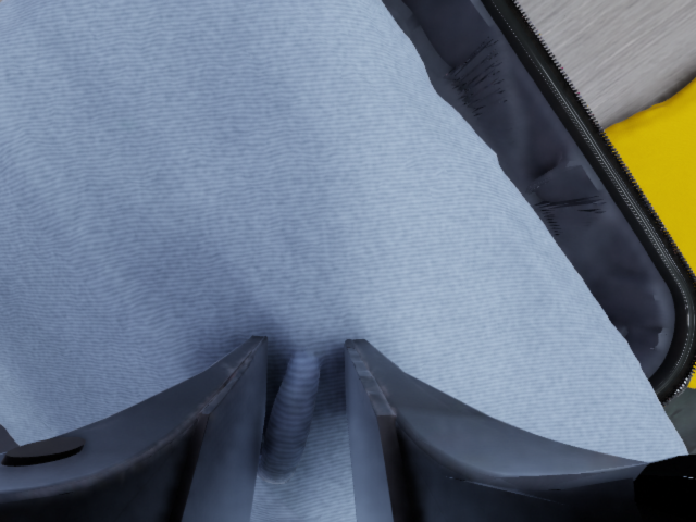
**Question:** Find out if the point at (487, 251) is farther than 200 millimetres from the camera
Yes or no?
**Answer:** No.

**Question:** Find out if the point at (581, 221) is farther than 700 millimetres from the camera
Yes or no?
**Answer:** No.

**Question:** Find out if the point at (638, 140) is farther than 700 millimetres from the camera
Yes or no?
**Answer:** No.

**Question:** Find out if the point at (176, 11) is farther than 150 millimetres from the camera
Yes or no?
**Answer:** No.

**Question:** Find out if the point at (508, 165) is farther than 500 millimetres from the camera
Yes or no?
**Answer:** No.

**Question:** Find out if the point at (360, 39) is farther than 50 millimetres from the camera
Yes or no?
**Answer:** Yes.

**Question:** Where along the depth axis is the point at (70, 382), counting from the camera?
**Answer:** Looks like 126 millimetres.

